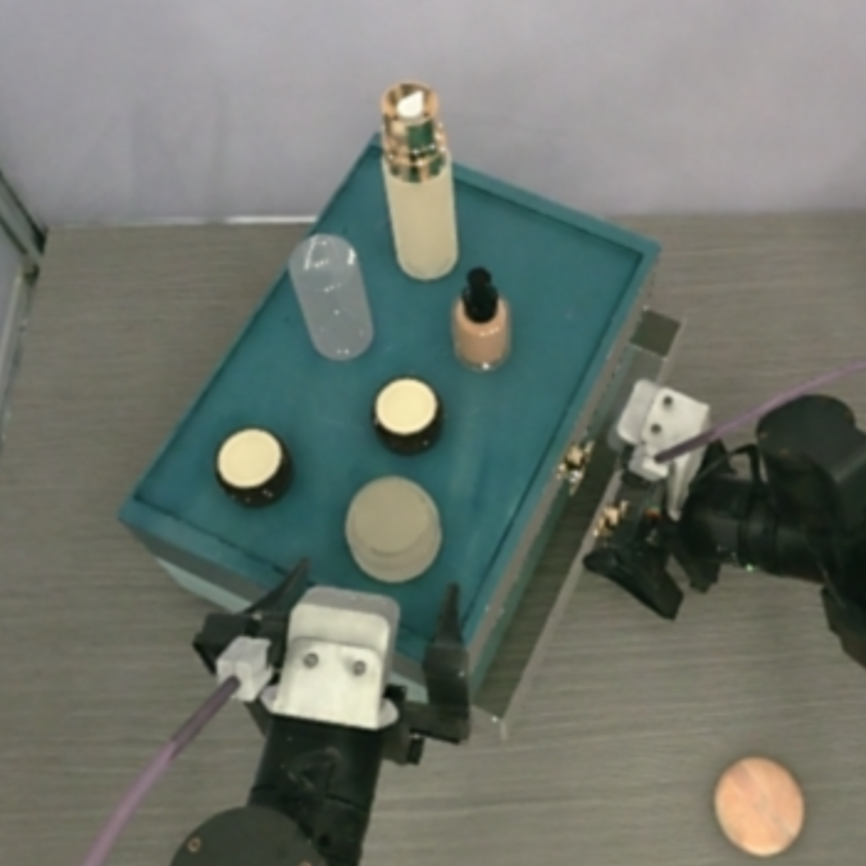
How wide does the hand have to open to take the translucent bottle near column 329, row 294?
Answer: 40 mm
What's the grasp width for the round peach powder puff?
Answer: 60 mm
How wide is the cream pump bottle near column 425, row 191 from the gripper's point of view?
Answer: 40 mm
How far is the cosmetic jar near column 415, row 410 to the round peach powder puff near column 763, row 830?
Answer: 369 mm
